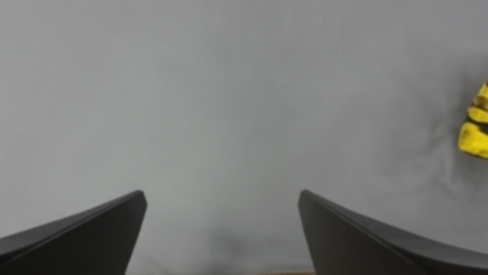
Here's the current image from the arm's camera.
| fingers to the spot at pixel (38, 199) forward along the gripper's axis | 0.145m |
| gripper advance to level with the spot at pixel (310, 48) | 0.363m |
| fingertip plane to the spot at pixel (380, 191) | 0.182m |
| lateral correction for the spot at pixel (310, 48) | right |
